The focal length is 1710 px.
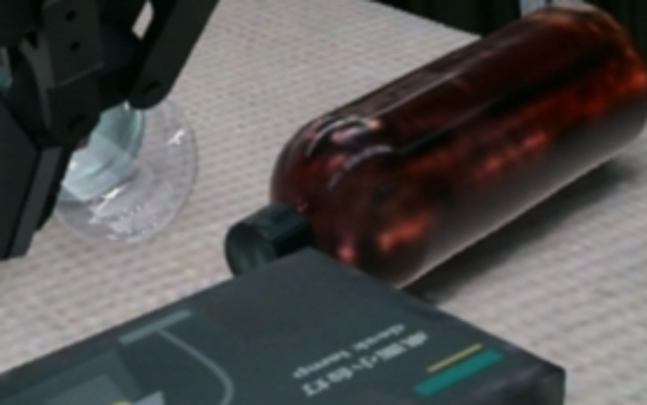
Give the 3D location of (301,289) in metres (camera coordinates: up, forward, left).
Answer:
(-0.023, 0.457, 0.006)

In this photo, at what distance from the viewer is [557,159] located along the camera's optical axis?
2.053 feet

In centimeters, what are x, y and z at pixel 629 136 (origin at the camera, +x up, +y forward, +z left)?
(2.6, 66.6, -11.7)

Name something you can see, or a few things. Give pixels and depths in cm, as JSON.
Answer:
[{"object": "brown bottle", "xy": [489, 98], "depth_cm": 60.6}]

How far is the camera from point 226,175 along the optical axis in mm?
730

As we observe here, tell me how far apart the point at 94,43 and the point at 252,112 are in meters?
0.448

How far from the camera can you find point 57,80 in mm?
354

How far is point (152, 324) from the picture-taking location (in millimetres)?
448

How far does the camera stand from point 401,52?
861 mm

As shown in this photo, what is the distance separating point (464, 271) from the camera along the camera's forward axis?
618mm

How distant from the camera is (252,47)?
0.895 metres

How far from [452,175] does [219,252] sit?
0.378ft

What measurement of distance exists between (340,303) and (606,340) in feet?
0.466

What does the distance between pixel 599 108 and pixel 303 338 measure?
0.246m

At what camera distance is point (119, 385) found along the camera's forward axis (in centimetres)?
41.9
